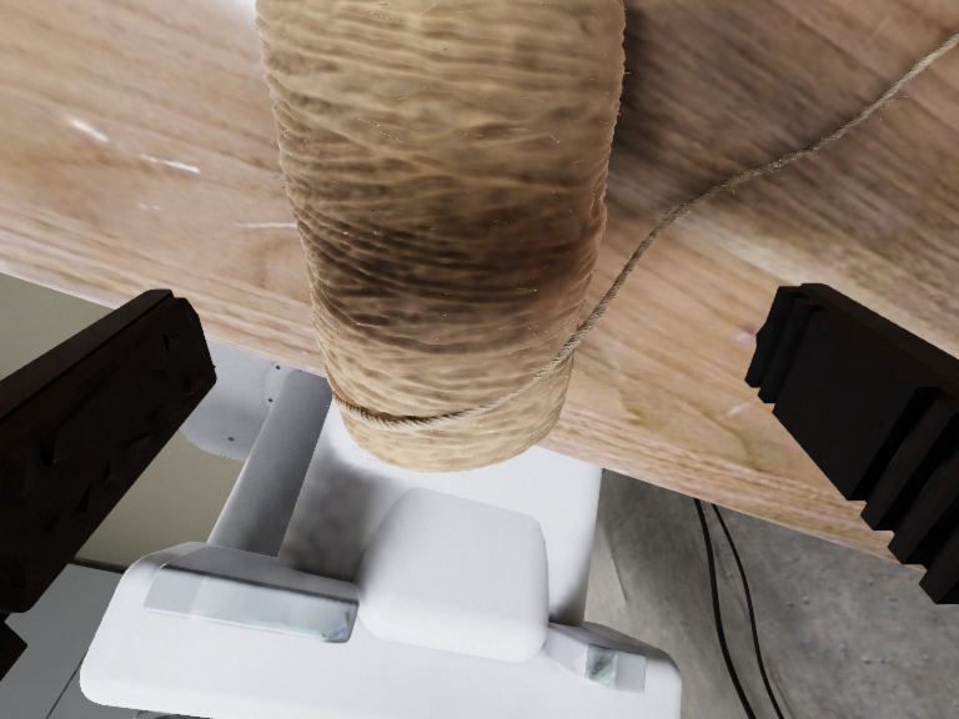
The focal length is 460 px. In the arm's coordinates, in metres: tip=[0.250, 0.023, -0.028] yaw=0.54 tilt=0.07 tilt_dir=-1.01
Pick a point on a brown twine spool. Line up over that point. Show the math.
Brown twine spool: pixel (495, 161)
Where the gripper would land: (484, 277)
Offset right in the picture: about 0.002 m
Offset up in the picture: about 0.020 m
Picture right, in the arm's axes = (cos(yaw), sin(yaw)) = (cos(0.54), sin(0.54)) = (0.858, 0.514)
Picture up, in the arm's axes = (-sin(yaw), cos(yaw)) = (-0.514, 0.858)
Move = offset right * picture right + offset up * picture up = 0.002 * (0.858, 0.514) + 0.020 * (-0.514, 0.858) = (-0.009, 0.018) m
New position = tip + move = (0.250, 0.023) + (-0.009, 0.018) = (0.241, 0.041) m
Length of the move = sqrt((-0.009)^2 + 0.018^2) = 0.02012 m
Lined up before the move (within 0.02 m)? 0.02012 >= 0.02, so no
